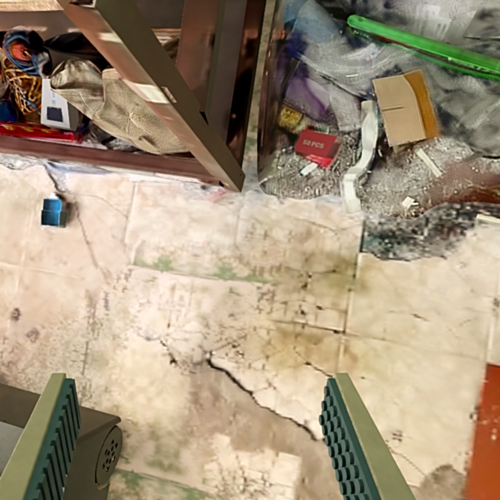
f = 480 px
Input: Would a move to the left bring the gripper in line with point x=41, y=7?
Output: Yes.
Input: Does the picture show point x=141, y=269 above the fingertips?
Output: Yes.
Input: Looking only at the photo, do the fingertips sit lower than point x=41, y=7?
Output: Yes.
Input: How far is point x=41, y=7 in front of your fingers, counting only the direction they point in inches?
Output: 15.8 inches.
